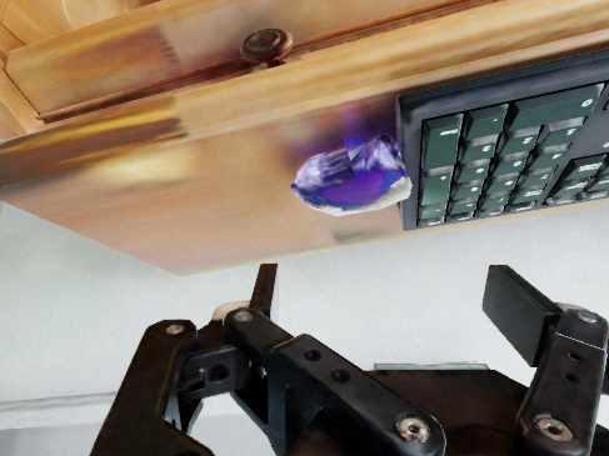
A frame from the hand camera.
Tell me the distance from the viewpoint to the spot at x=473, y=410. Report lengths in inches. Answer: 3.2
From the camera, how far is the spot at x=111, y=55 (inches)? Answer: 8.3
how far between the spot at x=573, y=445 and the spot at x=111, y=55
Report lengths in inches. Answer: 9.8
